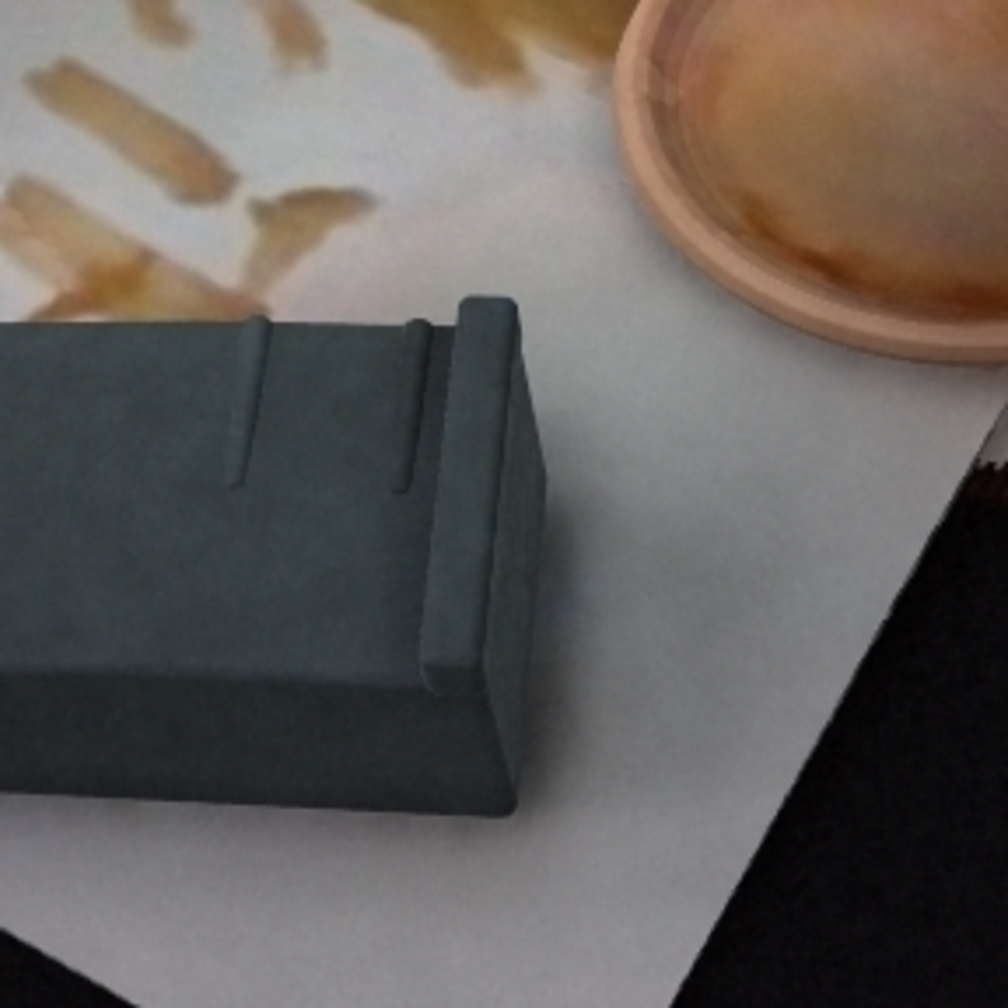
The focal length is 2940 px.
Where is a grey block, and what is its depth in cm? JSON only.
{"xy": [274, 603], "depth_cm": 39.1}
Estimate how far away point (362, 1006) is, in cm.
40.4
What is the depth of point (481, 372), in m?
0.40
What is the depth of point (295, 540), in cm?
39.6
